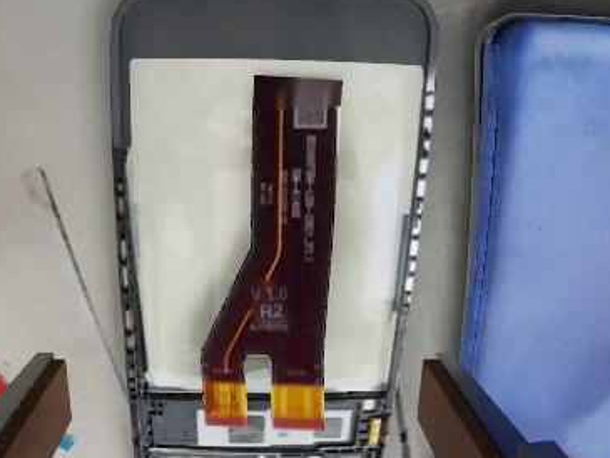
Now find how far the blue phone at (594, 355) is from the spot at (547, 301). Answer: approx. 0.026 m
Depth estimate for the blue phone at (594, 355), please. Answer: approx. 0.166 m
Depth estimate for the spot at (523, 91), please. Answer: approx. 0.136 m
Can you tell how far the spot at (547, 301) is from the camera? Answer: approx. 0.157 m
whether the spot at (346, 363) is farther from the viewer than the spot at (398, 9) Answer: yes
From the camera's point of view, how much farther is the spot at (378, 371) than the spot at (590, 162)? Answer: approx. 0.034 m
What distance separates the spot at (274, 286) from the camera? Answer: approx. 0.156 m
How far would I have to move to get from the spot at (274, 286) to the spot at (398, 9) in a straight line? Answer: approx. 0.071 m
